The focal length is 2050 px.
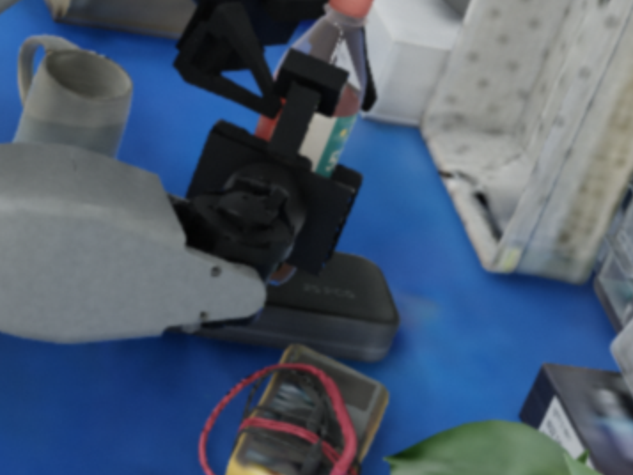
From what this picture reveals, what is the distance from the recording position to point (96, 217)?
3.791 ft

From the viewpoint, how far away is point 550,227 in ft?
5.686

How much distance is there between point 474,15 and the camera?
1.875m

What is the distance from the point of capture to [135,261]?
1174mm

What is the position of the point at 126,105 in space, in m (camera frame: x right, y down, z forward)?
(-0.146, -0.102, 1.587)

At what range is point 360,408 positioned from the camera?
1.443 m

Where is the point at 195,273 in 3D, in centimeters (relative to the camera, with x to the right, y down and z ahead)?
(-7.0, 2.1, 118.8)

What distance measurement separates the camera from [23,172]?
1.172 meters

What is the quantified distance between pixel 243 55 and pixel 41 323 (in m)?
0.283

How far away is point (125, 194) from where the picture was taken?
119.0 centimetres

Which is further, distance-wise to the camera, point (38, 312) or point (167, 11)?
point (167, 11)

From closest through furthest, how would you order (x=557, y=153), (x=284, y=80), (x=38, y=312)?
(x=38, y=312) → (x=284, y=80) → (x=557, y=153)

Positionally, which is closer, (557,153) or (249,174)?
(249,174)

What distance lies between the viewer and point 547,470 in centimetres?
108.6

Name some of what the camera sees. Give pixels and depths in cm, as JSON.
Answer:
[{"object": "fabric-lined basket", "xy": [550, 23], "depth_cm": 188.2}]

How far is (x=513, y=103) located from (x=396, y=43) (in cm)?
13.1

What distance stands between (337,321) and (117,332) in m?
0.374

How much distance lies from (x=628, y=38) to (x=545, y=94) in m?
0.254
